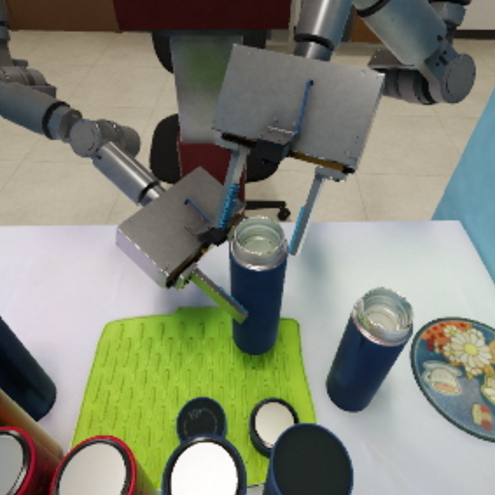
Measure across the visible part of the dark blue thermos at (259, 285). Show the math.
Physical span ~ 5.7 cm
Opposite edges: (230, 285), (282, 285)
Span in pixels = 282 - 230 = 52 px
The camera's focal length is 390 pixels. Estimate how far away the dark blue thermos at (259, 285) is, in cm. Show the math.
Distance = focal length * physical span / span in pixels = 390 * 5.7 / 52 = 42.8 cm
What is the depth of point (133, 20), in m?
0.59
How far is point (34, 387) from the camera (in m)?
0.48
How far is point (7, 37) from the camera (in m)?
0.64
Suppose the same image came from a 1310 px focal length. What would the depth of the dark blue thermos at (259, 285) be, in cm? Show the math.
Distance = focal length * physical span / span in pixels = 1310 * 5.7 / 52 = 143.6 cm
